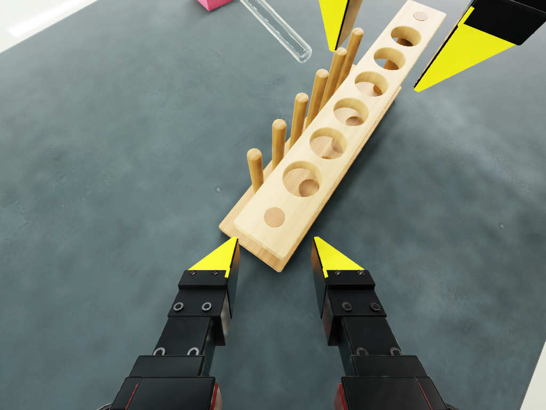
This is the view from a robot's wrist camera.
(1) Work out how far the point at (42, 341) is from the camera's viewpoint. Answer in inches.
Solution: Depth: 6.8 inches.
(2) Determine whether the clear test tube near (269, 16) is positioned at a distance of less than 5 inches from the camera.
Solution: no
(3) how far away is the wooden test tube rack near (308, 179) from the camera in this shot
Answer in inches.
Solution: Looks like 8.1 inches.
